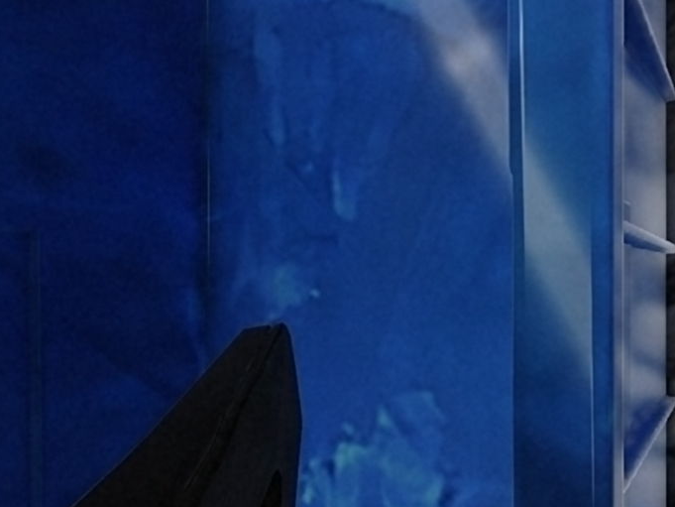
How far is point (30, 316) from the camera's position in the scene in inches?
8.17

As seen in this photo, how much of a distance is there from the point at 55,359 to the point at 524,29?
0.488ft

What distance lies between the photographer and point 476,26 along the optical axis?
0.22m

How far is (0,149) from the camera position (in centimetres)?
20.1

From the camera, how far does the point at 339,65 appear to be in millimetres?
237

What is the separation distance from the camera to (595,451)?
9.2 centimetres

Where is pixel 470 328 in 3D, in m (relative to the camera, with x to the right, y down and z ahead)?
(0.032, 0.018, 0.217)

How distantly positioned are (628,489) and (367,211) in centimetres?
10.9

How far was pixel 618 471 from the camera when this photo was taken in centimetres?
9.4

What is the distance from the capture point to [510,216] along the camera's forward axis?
0.21 meters

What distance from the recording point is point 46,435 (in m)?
0.21

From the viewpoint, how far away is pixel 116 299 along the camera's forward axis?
0.747 ft

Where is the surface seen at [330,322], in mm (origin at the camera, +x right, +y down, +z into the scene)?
(-2, 18, 236)

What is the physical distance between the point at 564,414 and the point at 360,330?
139 mm

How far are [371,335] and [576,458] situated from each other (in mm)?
138

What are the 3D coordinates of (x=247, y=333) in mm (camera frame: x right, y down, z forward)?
(-9, 8, 89)

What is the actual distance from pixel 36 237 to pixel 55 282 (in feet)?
0.04

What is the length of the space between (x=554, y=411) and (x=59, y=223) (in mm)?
148

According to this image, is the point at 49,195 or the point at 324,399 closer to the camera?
the point at 49,195
